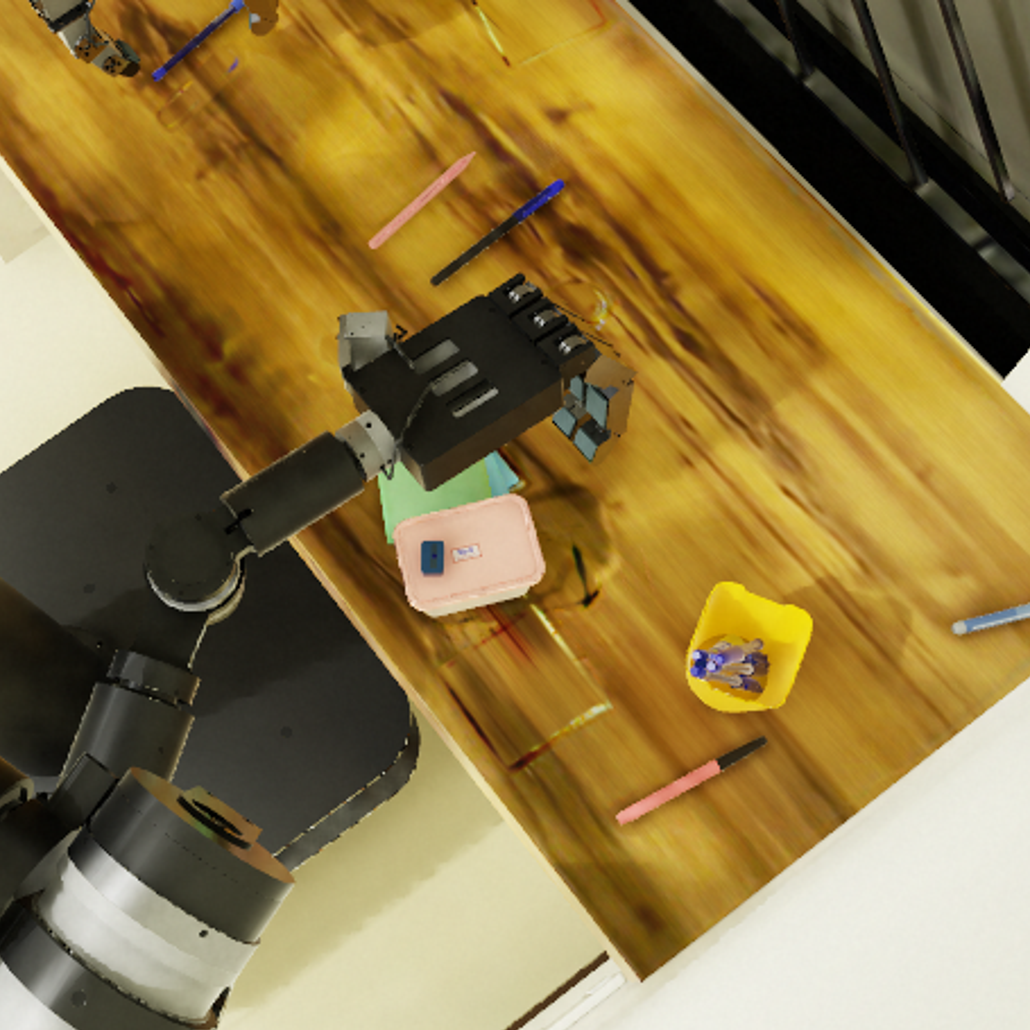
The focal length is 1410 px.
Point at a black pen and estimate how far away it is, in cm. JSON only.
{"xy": [485, 243], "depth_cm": 126.1}
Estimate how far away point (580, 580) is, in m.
1.171
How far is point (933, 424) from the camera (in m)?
1.183
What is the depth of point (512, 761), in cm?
113.2
